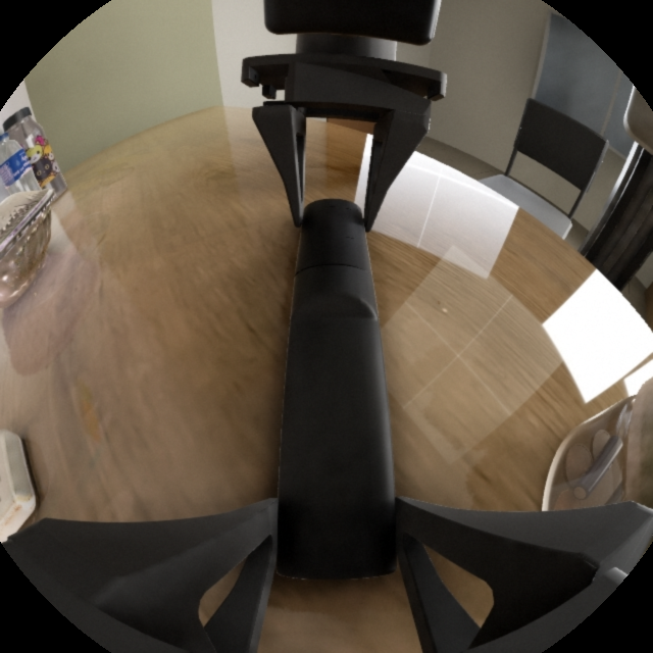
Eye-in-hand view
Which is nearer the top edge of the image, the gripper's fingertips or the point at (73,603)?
The gripper's fingertips.

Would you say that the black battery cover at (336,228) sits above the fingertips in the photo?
Yes.

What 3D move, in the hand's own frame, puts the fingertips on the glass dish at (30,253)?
Left by 11.0 inches, up by 5.5 inches and forward by 1.7 inches.

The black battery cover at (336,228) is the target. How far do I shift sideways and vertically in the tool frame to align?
Right by 0.1 inches and up by 5.0 inches.

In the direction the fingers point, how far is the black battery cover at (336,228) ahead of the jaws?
2.2 inches.

